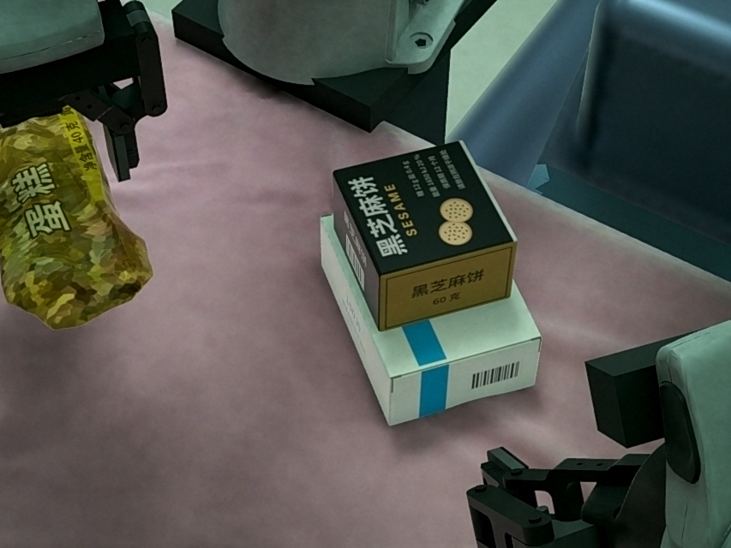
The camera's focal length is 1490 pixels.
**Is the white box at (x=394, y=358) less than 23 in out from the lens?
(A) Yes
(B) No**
(B)

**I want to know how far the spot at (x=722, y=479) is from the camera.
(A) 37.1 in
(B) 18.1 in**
(B)

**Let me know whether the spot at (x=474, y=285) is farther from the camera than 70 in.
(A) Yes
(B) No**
(B)

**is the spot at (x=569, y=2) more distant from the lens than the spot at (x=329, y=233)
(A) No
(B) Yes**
(B)

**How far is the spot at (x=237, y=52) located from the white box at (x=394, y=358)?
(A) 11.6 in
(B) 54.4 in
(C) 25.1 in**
(A)

